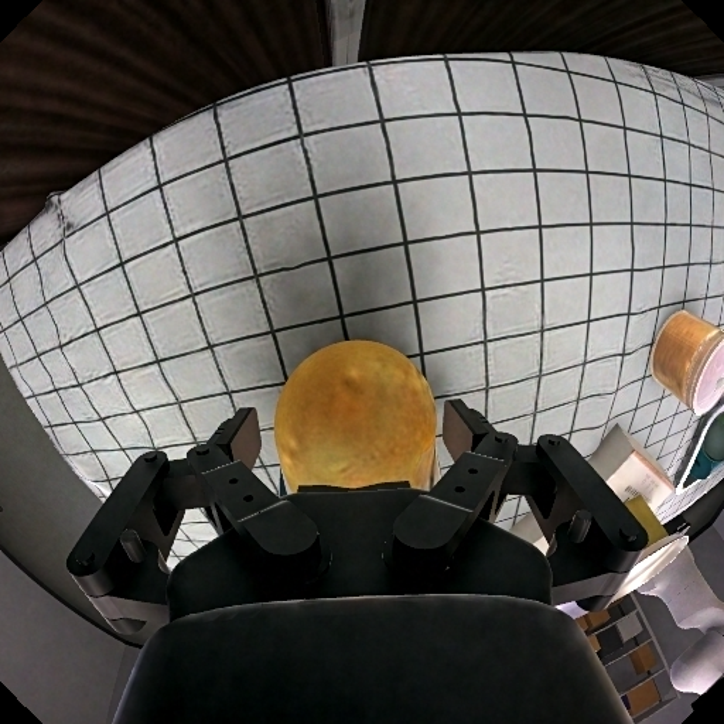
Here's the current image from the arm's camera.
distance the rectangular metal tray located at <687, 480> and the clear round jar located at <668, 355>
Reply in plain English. It's about 371 millimeters.
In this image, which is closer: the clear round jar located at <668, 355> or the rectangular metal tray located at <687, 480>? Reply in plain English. The nearer one is the clear round jar.
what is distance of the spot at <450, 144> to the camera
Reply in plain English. 163 millimeters from the camera.
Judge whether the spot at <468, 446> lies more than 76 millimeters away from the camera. Yes.
